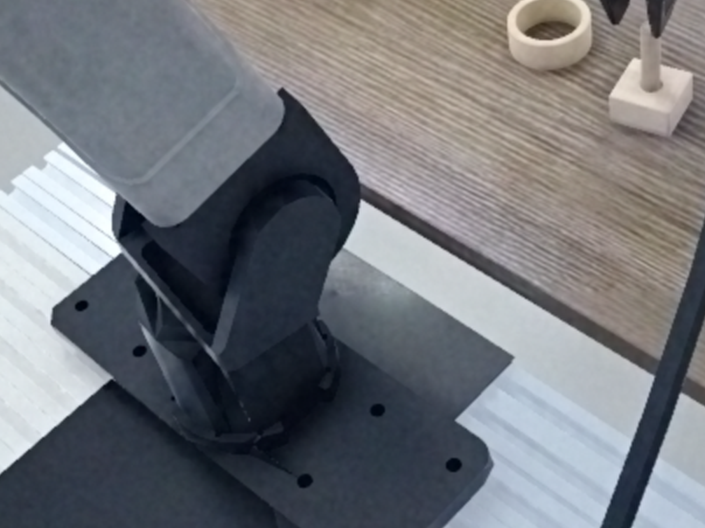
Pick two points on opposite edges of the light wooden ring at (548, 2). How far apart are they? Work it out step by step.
Actual span ≈ 4.0 cm
Edges: (507, 30), (591, 30)
Span in pixels = 591 - 507 = 84 px
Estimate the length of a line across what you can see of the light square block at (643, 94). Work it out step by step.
Actual span ≈ 3.4 cm
Edges: (616, 87), (687, 107)
Span in pixels = √((687 - 616)² + (107 - 87)²) = 74 px
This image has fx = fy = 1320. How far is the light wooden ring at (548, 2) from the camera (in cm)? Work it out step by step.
Depth = focal length × actual span / span in pixels = 1320 × 4.0 / 84 = 62.9 cm
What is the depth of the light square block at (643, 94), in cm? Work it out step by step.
Depth = focal length × actual span / span in pixels = 1320 × 3.4 / 74 = 60.6 cm
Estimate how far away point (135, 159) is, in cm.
38.6
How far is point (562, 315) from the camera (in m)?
0.55
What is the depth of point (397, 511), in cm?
48.3
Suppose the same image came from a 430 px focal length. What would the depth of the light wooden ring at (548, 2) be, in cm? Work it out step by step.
Depth = focal length × actual span / span in pixels = 430 × 4.0 / 84 = 20.5 cm
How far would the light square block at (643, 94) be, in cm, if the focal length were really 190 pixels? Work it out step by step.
Depth = focal length × actual span / span in pixels = 190 × 3.4 / 74 = 8.7 cm
